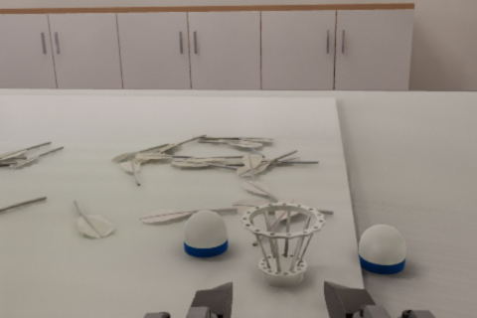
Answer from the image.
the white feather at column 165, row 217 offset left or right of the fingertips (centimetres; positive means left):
7
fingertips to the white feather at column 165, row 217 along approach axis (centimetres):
12
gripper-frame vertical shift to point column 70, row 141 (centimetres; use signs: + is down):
-6
